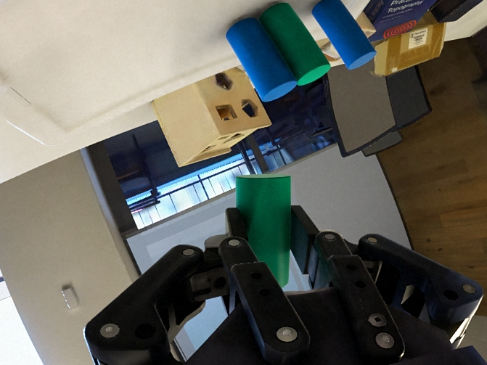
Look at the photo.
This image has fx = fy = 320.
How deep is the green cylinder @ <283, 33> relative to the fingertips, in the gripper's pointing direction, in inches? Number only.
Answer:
2.9
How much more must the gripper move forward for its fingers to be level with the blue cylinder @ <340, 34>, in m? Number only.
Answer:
0.088
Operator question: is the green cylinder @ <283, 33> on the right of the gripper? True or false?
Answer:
True.
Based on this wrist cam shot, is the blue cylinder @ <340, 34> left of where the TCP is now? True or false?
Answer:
False.
